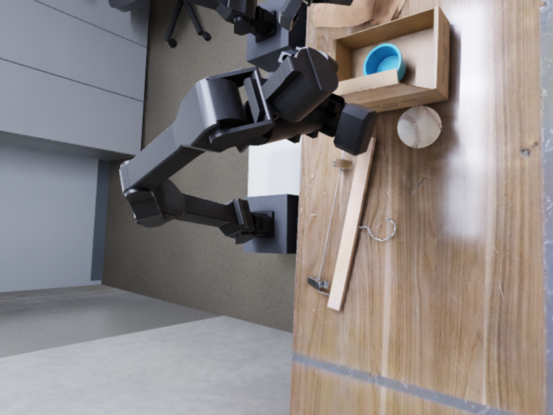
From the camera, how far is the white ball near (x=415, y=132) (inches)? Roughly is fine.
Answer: 26 in.
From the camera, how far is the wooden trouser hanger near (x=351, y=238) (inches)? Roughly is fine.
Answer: 31 in.
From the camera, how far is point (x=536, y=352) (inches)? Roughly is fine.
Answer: 23 in.
